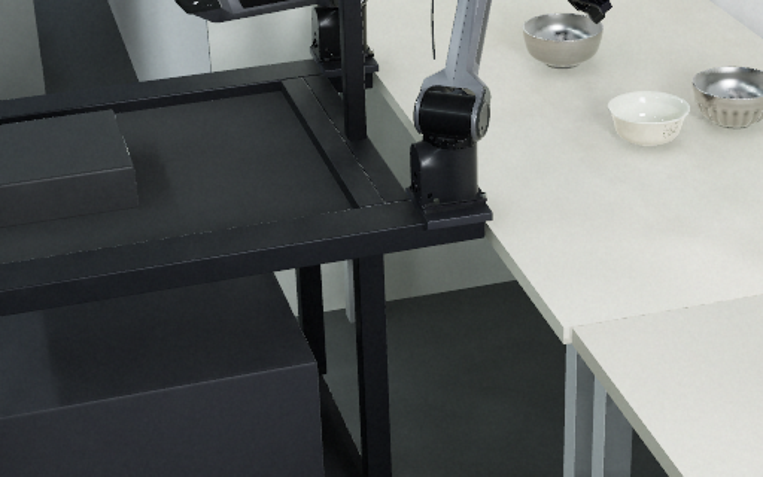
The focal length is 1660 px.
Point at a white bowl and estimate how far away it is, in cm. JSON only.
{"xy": [650, 128], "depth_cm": 255.0}
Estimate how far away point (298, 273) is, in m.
2.962
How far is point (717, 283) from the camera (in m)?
2.197
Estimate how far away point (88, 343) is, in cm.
264.4
